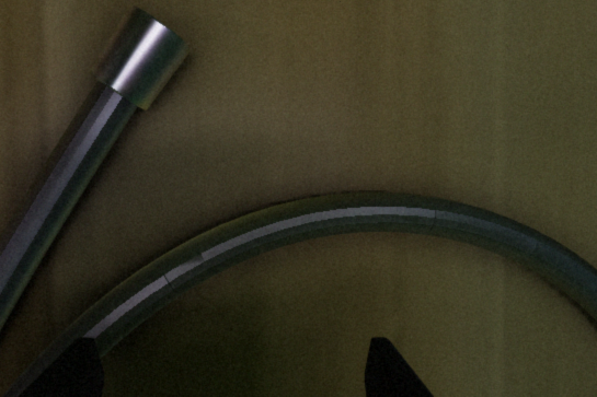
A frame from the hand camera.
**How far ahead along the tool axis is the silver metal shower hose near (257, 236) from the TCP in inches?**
2

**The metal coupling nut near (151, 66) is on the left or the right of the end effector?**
left

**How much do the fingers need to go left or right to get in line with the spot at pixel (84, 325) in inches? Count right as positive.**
-2

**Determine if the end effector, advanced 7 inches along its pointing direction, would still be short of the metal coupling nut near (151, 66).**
no

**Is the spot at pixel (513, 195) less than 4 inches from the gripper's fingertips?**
no

